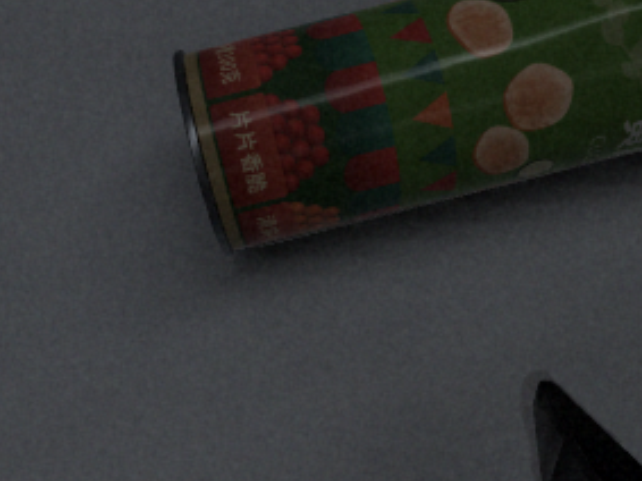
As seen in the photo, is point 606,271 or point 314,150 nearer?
point 314,150

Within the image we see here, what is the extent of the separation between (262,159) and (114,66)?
11.7cm

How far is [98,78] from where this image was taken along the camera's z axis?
310 mm

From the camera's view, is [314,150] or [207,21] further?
[207,21]

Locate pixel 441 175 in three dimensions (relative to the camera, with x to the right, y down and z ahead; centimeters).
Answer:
(3.5, -1.9, 23.9)

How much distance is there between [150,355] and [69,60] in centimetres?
12.8

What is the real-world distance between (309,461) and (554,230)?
4.46 inches

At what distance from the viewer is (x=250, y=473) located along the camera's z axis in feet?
0.836

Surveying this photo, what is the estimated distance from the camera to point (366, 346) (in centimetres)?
26.8

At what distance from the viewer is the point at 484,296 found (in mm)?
272

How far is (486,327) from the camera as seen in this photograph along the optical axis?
26.8 centimetres

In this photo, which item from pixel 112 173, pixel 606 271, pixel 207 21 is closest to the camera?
pixel 606 271

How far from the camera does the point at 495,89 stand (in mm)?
228

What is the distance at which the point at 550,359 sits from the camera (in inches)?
10.38

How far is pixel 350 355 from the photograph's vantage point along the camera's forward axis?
267 mm

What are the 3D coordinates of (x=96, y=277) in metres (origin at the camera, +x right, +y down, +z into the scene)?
(-0.080, 0.013, 0.280)

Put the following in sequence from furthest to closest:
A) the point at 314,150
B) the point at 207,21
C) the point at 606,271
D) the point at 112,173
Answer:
1. the point at 207,21
2. the point at 112,173
3. the point at 606,271
4. the point at 314,150

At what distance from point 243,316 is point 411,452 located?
0.230 feet

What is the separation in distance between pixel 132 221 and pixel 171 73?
0.063 m

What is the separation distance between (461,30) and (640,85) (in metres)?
0.053

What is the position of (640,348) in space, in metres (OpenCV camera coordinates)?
(0.101, 0.034, 0.264)

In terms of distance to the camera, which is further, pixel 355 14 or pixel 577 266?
pixel 577 266

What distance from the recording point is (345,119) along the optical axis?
0.226m
